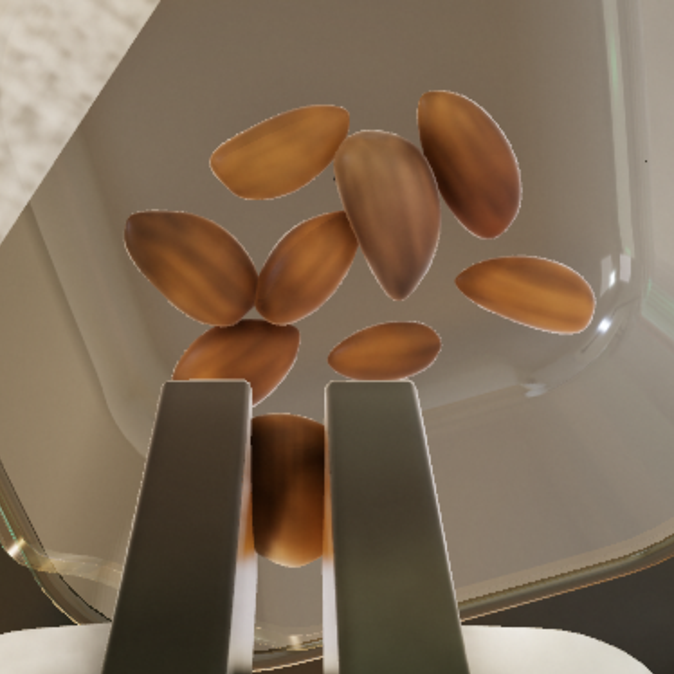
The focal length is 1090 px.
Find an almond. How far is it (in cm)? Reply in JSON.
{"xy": [184, 244], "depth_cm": 12.6}
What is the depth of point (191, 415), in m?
0.08
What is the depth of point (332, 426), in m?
0.08
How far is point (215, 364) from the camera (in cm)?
13.5
